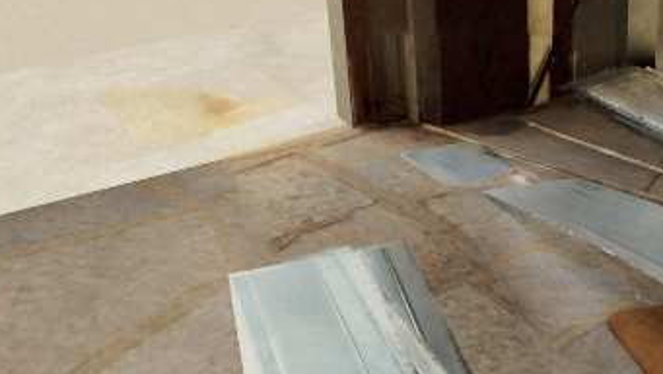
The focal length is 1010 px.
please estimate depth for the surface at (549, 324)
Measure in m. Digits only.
2.09

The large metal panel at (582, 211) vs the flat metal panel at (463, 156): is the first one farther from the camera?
nope

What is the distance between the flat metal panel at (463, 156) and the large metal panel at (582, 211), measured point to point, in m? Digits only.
0.60

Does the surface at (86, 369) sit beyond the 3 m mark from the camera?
nope

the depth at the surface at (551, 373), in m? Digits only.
1.95

